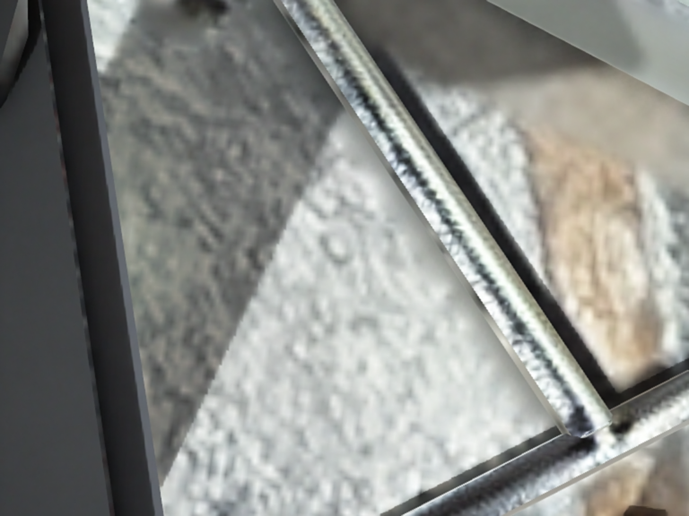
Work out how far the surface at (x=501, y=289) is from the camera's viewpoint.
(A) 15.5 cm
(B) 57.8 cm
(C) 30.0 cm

B

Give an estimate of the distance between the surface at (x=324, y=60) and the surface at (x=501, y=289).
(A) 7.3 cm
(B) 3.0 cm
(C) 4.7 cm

A

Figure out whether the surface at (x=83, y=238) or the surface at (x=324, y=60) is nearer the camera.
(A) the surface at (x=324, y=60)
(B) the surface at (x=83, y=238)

B

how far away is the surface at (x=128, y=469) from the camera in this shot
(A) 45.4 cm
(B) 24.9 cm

B

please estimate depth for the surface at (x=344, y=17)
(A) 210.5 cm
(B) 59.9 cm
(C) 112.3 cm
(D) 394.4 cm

B

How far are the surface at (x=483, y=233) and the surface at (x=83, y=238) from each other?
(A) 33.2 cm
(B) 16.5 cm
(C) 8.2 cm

A

